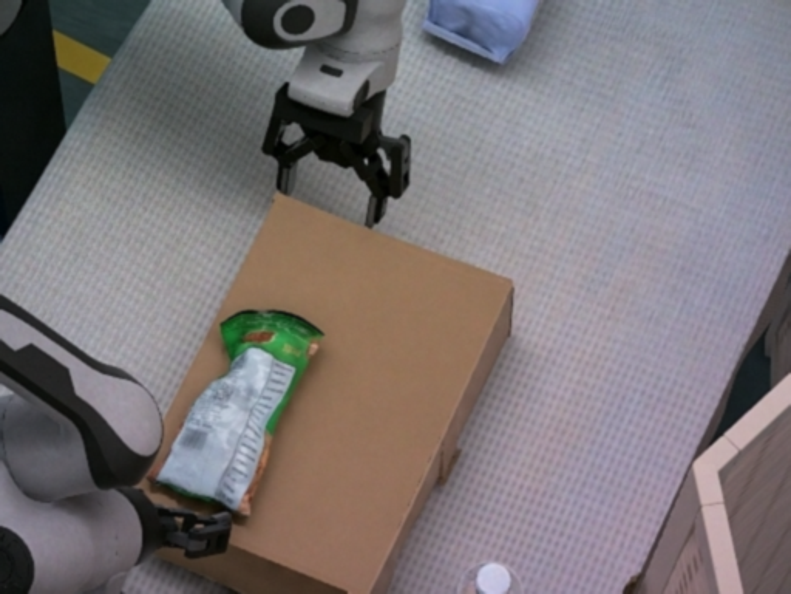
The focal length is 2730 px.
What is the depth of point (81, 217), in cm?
281.6
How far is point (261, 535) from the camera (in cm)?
255.6
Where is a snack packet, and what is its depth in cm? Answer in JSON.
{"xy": [204, 458], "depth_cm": 254.8}
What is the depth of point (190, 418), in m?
2.565
